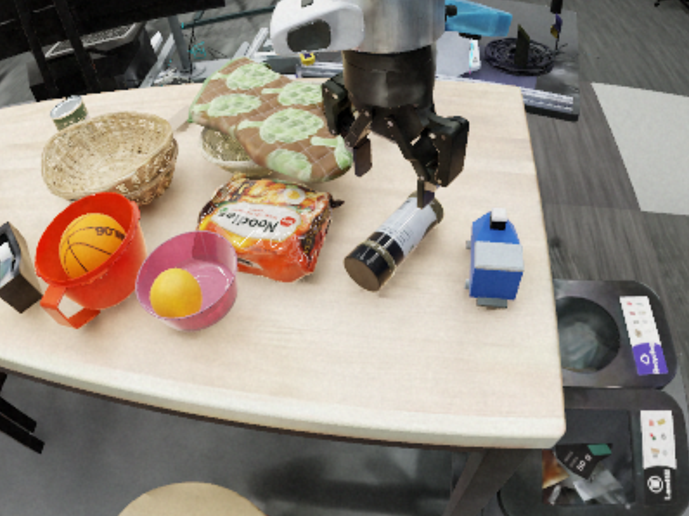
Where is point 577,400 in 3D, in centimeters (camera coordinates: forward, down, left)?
(84.1, 28.1, -45.1)

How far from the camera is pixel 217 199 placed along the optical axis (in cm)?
58.7

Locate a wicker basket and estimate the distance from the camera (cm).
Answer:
[128,182], 58.7 cm

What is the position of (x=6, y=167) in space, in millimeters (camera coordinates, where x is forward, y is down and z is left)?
(783, -177, 668)

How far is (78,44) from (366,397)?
71.92 inches

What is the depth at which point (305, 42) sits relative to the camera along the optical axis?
316 millimetres

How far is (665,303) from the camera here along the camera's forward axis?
5.050ft

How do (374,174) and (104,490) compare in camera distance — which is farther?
(104,490)

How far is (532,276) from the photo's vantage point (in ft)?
1.663

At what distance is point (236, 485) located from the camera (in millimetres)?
1340

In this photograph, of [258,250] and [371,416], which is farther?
[258,250]

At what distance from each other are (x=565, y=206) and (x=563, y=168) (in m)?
0.262

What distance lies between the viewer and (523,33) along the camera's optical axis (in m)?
0.877

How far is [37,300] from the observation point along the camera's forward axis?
555 millimetres

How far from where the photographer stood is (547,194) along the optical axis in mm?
1960

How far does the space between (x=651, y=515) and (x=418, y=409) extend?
0.651 m

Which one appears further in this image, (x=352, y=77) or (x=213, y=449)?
(x=213, y=449)

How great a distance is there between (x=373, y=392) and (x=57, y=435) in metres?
1.591
